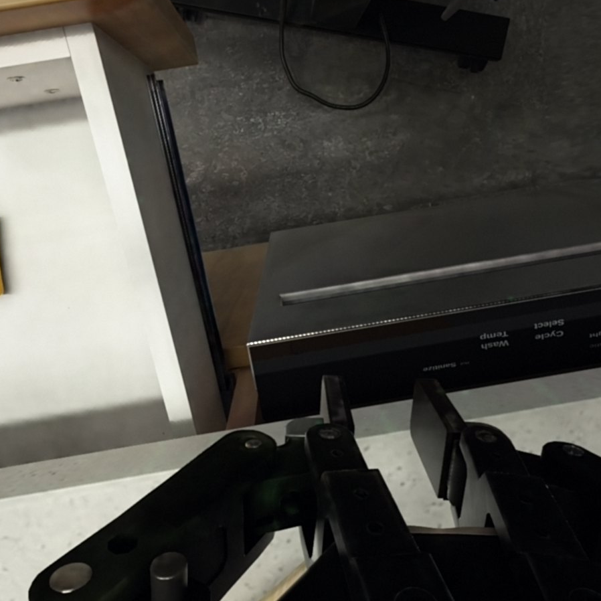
depth from camera for pixel (61, 454)
Report lengths in cm. Return JSON.
=> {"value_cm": 38.3}
Assess if pixel (541, 593) is at a larger distance from the camera than pixel (464, 184). Return JSON.
=> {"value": false}
How far does the camera sit from pixel (219, 124) in cm? Return JSON.
=> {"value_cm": 99.7}
how far between pixel (541, 593) and pixel (289, 591)
Report lengths in cm. Return JSON.
=> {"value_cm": 3.8}
Which one is farther, camera-wise: pixel (592, 57) or pixel (289, 591)? Return JSON.
=> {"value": "pixel (592, 57)"}
what depth is pixel (320, 6) at
Report lengths in cm. Return JSON.
=> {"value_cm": 79.1}
How far off is pixel (61, 454) from pixel (219, 124) in cm? Return JSON.
=> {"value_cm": 77.0}
